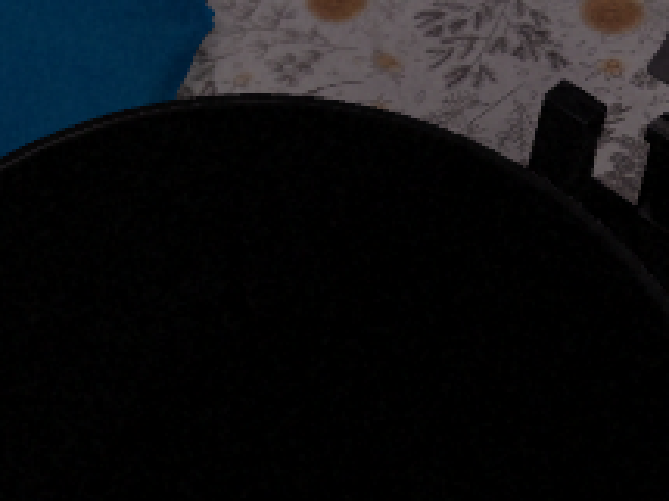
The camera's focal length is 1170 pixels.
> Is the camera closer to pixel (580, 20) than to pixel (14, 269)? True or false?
False
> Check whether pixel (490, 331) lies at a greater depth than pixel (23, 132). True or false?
False
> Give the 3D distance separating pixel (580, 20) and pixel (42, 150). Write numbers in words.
Fifty-two centimetres
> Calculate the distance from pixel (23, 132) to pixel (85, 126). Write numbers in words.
Thirty-seven centimetres
